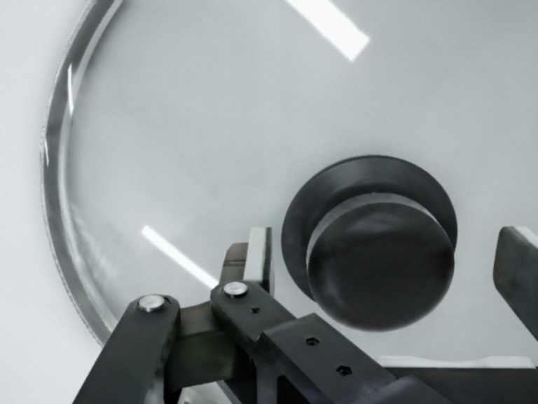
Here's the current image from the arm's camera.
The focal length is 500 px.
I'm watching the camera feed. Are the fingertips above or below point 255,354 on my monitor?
In the photo, the fingertips are above point 255,354.
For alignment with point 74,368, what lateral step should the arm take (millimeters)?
To be in line with point 74,368, the fingertips should slide 129 mm to the left.
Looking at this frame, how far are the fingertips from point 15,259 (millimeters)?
Point 15,259 lies roughly 154 mm from the fingertips.
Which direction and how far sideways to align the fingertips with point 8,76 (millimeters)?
For the fingers to line up with point 8,76, the hand should shift 136 mm to the left.
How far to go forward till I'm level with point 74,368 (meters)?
The forward offset of point 74,368 from the gripper's fingertips along the approach axis is 0.04 m.
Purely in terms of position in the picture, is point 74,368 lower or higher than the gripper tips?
In the picture, point 74,368 appears lower than the gripper tips.
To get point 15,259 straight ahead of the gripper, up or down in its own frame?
To aim directly at point 15,259, the end effector must shift, in its own frame, down.
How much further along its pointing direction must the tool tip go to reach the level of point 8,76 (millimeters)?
Ignoring sideways offset, point 8,76 is ahead of the fingertips along the approach axis by 39 mm.
